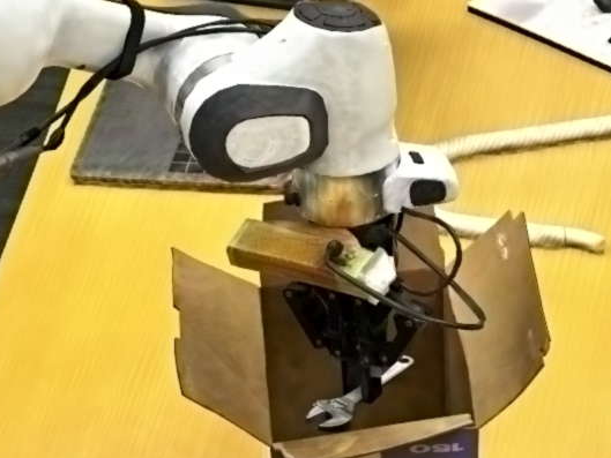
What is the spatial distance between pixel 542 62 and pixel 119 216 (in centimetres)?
49.2

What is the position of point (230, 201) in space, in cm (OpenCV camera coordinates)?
(-7.3, -2.7, 490.6)

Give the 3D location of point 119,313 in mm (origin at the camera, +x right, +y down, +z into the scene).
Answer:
(-174, 79, 4746)

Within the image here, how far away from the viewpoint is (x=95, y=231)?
15.983ft

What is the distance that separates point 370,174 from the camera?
4090 mm

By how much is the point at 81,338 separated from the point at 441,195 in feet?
2.231

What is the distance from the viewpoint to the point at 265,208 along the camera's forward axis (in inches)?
169.67

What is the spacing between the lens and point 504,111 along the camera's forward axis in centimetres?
502.5

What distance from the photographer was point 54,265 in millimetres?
4822

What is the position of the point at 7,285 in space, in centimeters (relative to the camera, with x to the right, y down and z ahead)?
(-28.2, 5.4, 479.7)

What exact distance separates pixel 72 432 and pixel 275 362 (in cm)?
28.7

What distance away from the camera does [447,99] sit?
505.0 cm

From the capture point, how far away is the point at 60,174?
496.3 cm

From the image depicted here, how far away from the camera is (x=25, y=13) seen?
12.993ft

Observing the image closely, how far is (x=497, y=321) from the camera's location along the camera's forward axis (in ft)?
13.894
